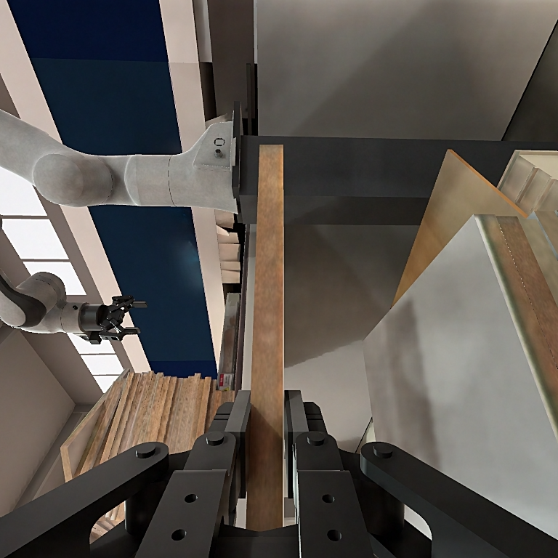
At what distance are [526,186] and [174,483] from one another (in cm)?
33.4

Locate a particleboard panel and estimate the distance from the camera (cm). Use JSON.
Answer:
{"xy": [131, 439], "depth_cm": 64.4}

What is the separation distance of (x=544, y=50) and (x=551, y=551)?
145.9 cm

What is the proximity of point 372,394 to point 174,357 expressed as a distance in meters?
1.773

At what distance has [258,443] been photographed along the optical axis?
0.121 m

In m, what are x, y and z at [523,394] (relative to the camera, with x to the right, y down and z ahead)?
(0.109, 0.051, 0.150)

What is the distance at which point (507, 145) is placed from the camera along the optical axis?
2.410 feet

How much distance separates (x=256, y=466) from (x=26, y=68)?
131.5cm

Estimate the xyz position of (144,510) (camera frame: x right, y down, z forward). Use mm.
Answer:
(-35, 60, 87)

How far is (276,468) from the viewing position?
118mm

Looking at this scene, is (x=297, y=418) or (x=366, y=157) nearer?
(x=297, y=418)

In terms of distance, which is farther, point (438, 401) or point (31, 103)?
point (31, 103)

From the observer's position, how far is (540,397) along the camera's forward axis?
14.1cm

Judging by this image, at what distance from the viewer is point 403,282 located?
0.513 m

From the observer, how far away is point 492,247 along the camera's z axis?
0.175 metres

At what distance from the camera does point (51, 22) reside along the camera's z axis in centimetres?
91.2

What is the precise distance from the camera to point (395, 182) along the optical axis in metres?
0.698

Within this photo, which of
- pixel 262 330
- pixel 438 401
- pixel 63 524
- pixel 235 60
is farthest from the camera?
pixel 235 60
